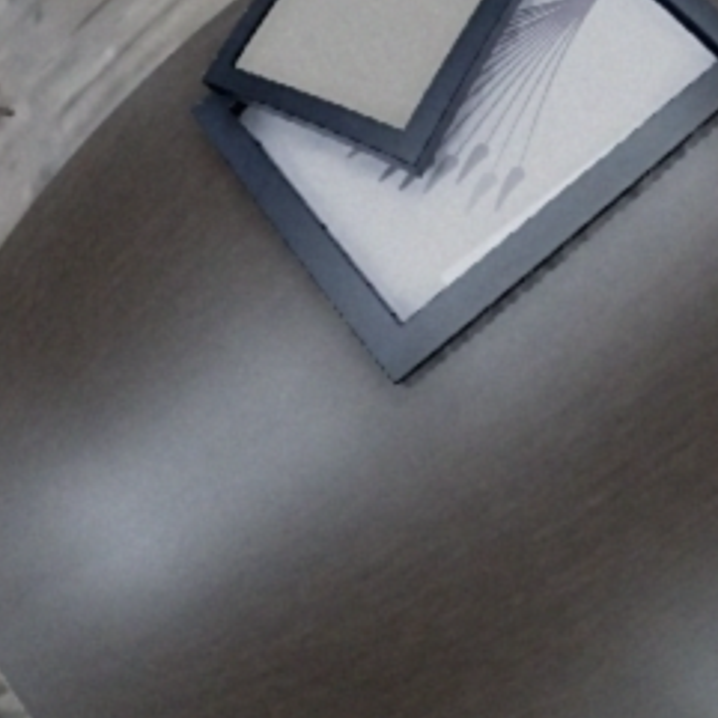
Q: How far is the surface at <290, 224> from me, looking through this camera? Roughly is fine. Tell me briefly.
A: The depth of the surface at <290, 224> is 20 centimetres.
Q: Depth comparison between the surface at <588, 108> and the surface at <475, 677>: which is farther? Answer in a sentence.
A: Comparing how far the surface at <588, 108> and the surface at <475, 677> are from the camera, the farther is the surface at <475, 677>.
Q: Looking at this photo, what's the depth of the surface at <692, 370>? Roughly is fine. Answer in a sentence.
A: In camera coordinates, the surface at <692, 370> has a depth of 17 centimetres.
Q: Would you say the surface at <144, 415> lies more than 50 centimetres from where the camera is?
A: Nope
Q: camera to the surface at <198, 299> distance pls
Roughly is fine. Answer in a sentence.
A: The surface at <198, 299> has a depth from the camera of 23 centimetres.
Q: depth of the surface at <347, 16>
Roughly is fine. Tell me briefly.
A: The depth at the surface at <347, 16> is 18 centimetres.
